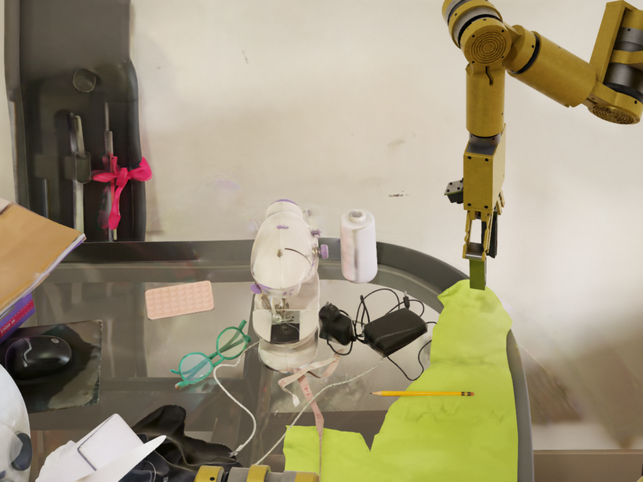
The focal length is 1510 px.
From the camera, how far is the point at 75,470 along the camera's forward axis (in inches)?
70.17

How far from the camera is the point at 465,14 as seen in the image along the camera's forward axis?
6.302 ft

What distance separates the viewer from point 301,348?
2.138 meters

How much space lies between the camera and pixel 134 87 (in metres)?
2.281

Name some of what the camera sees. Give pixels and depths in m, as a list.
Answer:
- black power adapter (403,327): 2.173 m
- pink pill blister card (166,306): 2.269 m
- green eyeglasses (226,344): 2.174 m
- yellow pencil (470,393): 2.093 m
- black computer mouse (40,352): 2.165 m

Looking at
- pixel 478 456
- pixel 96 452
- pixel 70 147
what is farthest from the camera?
pixel 70 147

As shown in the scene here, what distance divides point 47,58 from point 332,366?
0.624 metres

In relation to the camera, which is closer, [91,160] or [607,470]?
[91,160]

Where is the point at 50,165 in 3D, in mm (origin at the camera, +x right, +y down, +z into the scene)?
(-426, -118, 2382)

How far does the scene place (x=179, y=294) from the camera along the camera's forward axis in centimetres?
228.8

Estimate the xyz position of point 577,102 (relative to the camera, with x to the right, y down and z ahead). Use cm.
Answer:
(34.2, -18.6, 202.2)

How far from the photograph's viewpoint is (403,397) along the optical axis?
6.886ft

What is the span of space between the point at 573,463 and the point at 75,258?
1.062 metres

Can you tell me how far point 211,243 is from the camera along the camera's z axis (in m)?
2.387

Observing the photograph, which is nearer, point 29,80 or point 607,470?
point 29,80

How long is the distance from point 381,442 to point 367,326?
0.199 m

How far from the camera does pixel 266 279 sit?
81.01 inches

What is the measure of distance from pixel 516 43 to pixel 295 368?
1.813 ft
